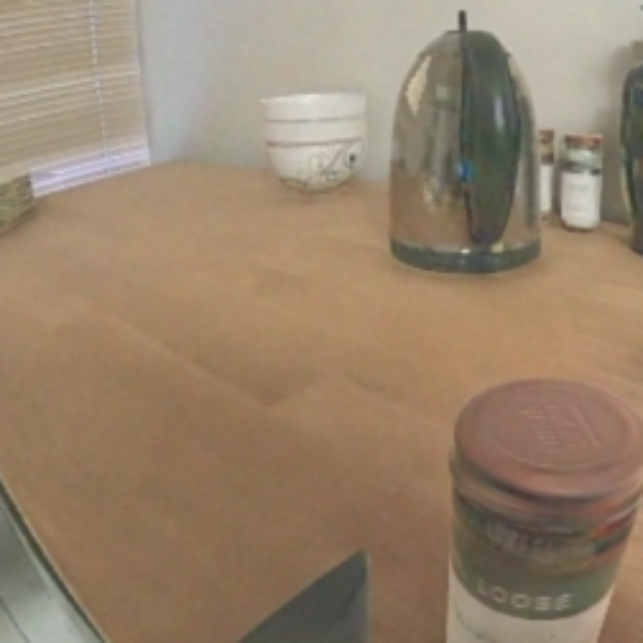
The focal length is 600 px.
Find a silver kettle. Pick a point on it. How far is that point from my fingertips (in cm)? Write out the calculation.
Where the fingertips would meet: pixel (537, 578), depth ≈ 14.4 cm
Silver kettle: pixel (478, 121), depth ≈ 42.0 cm
Ahead = object depth - fingertip depth = 42.0 - 14.4 = 27.6 cm
Right of the fingertips ≈ 1.7 cm
Down from the fingertips ≈ -23.4 cm
Total distance = √(ahead² + right² + down²) = √(27.6² + 1.7² + (-23.4)²) = 36.2 cm
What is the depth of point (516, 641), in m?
0.144
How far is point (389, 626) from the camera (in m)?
0.213
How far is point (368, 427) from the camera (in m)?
0.331
